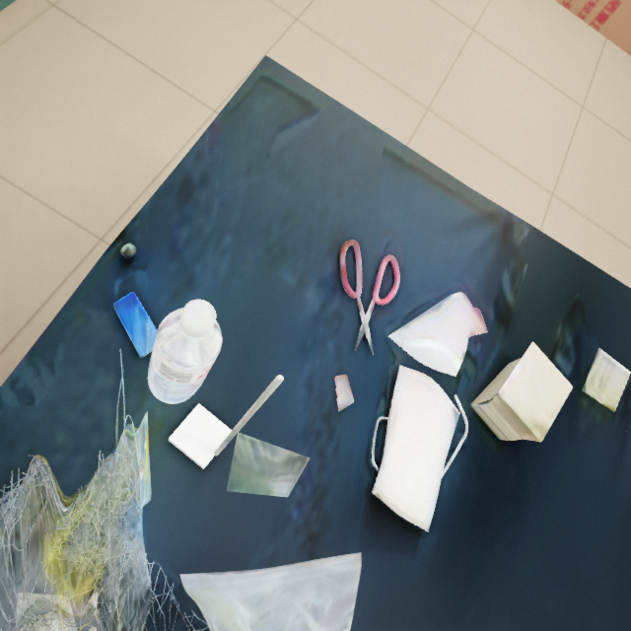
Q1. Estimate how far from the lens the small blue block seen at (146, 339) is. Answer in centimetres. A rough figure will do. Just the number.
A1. 71

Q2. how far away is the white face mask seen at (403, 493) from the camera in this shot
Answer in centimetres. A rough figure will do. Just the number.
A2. 74

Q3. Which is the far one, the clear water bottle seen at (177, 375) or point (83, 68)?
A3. point (83, 68)

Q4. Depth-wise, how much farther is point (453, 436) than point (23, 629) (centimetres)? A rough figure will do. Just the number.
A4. 26

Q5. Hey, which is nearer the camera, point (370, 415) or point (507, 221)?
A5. point (370, 415)

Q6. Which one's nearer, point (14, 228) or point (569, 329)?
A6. point (569, 329)

